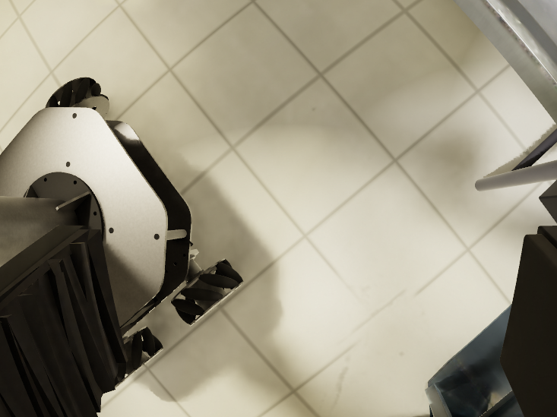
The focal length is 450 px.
Prompt: Can you tell if pixel (153, 345) is more than 80 cm away from the camera? Answer yes or no.
Response: yes

Prompt: In this picture, how far from the camera is pixel (108, 208), in centimeters?
Response: 93 cm

Prompt: Estimate how far pixel (111, 385) lies from pixel (525, 165) in the physical scene. In centimeters, please.
Response: 100 cm

Prompt: What is the distance between the camera and pixel (151, 339), in centimeters?
Response: 113 cm

Prompt: Estimate the true distance between pixel (153, 345) and pixel (108, 208). In centimeters, please.
Response: 40 cm

